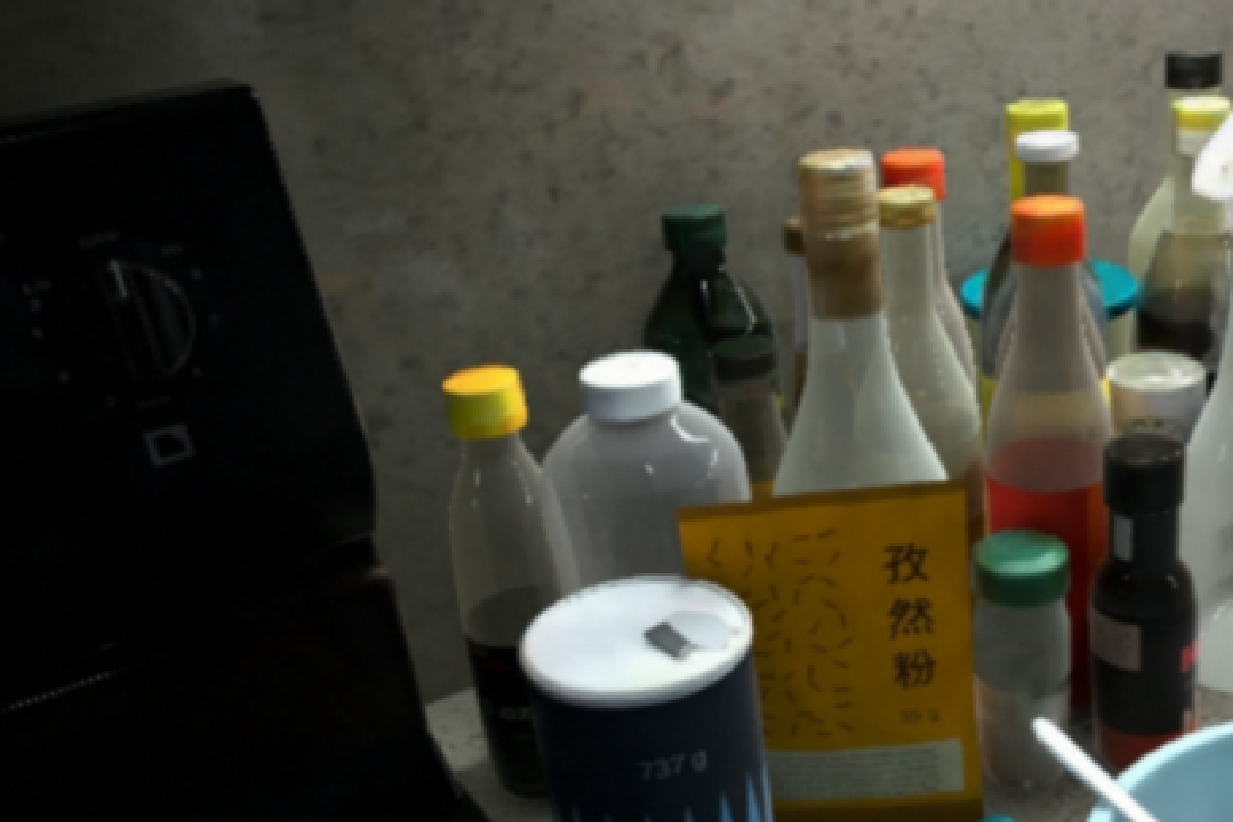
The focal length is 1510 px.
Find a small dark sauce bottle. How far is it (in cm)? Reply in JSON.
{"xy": [1137, 726], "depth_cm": 66.2}
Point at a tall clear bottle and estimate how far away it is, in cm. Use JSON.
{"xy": [839, 409], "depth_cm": 60.5}
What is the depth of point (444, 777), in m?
0.625
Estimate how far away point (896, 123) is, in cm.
83.1
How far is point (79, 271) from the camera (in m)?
0.527
